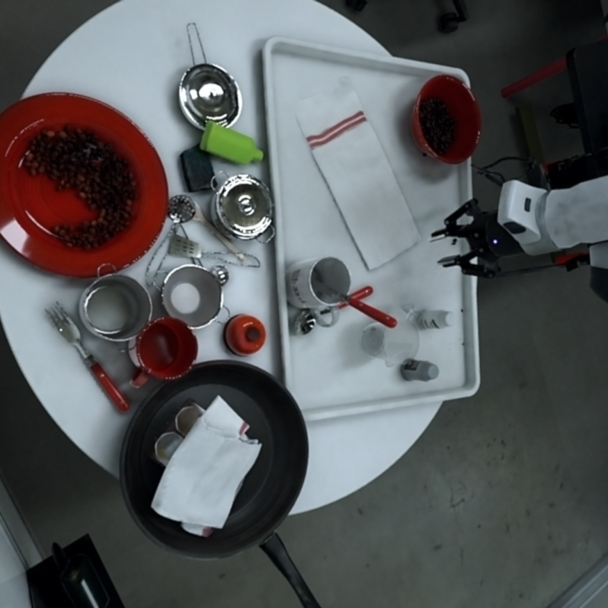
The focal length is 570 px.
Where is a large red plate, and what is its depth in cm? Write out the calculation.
Location: (6, 202)
Endpoints: (9, 247), (134, 122)
Apparent size = √((134 - 9)² + (247 - 122)²) = 177 px
Actual size ≈ 25.8 cm
Depth = focal length · actual size / apparent size = 570 · 25.8 / 177 = 83.1 cm
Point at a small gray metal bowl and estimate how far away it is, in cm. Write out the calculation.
Location: (195, 298)
Endpoints: (180, 265), (201, 327)
Apparent size = √((201 - 180)² + (327 - 265)²) = 65 px
Actual size ≈ 9.9 cm
Depth = focal length · actual size / apparent size = 570 · 9.9 / 65 = 86.8 cm
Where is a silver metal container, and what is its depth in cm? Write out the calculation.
Location: (103, 307)
Endpoints: (98, 336), (133, 278)
Apparent size = √((133 - 98)² + (336 - 278)²) = 68 px
Actual size ≈ 9.6 cm
Depth = focal length · actual size / apparent size = 570 · 9.6 / 68 = 80.5 cm
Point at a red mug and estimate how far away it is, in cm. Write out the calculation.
Location: (170, 358)
Endpoints: (130, 356), (197, 341)
Apparent size = √((197 - 130)² + (356 - 341)²) = 69 px
Actual size ≈ 10.6 cm
Depth = focal length · actual size / apparent size = 570 · 10.6 / 69 = 87.6 cm
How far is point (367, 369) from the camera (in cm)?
107.6
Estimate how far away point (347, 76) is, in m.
1.03
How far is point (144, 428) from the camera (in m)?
0.89
